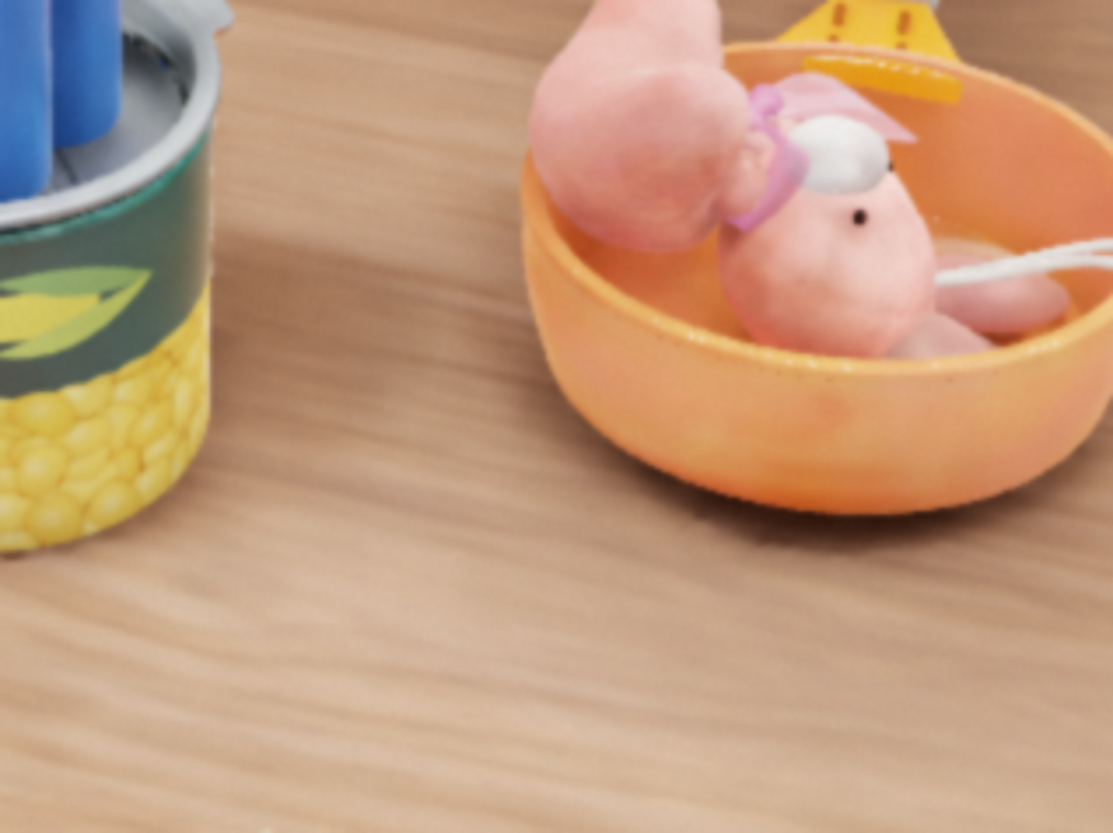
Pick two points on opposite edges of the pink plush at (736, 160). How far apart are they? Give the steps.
True span: about 7.7 cm
Edge pixels: (563, 52), (1011, 332)
Apparent span = sqrt((1011 - 563)^2 + (332 - 52)^2) = 528 px
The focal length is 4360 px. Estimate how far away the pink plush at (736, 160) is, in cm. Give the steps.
Depth = focal length * true span / apparent span = 4360 * 7.7 / 528 = 63.6 cm
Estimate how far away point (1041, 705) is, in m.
0.573
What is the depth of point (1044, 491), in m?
0.607
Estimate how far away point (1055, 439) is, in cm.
59.1
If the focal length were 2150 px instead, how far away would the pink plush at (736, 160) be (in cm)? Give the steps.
Depth = focal length * true span / apparent span = 2150 * 7.7 / 528 = 31.4 cm
